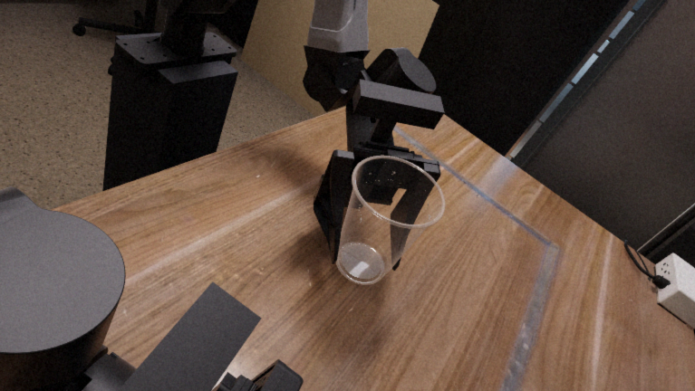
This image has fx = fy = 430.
In this picture, how far from the camera is the white power box at pixel (672, 272), in m? Number only.
0.791
Seen from the camera, which is farther off, point (490, 279) or the clear container at pixel (396, 184)?
point (490, 279)
Need to know the nearer one: point (370, 366) or point (222, 181).
point (370, 366)
distance camera point (220, 108)
Answer in m. Number only.
0.795
